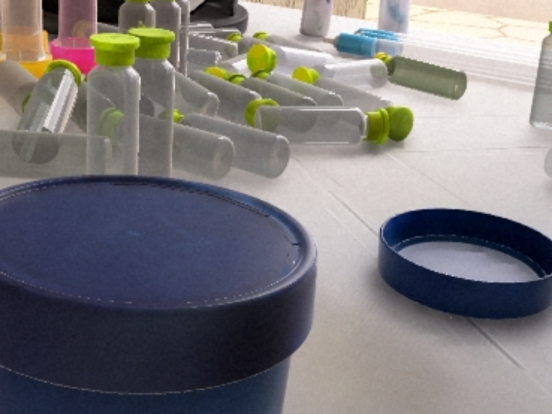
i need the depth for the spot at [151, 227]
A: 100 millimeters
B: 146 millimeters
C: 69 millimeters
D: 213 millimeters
B: 146 millimeters
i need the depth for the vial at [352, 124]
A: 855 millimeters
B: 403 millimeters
B: 403 millimeters
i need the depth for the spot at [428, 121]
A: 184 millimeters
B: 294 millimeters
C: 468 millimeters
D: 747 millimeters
C: 468 millimeters
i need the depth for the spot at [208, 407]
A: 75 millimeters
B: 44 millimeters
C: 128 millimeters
C: 128 millimeters
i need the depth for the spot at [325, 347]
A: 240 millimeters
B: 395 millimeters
A: 240 millimeters
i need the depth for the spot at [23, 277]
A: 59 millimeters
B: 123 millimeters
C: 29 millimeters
B: 123 millimeters
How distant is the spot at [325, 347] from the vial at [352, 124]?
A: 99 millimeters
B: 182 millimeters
B: 182 millimeters
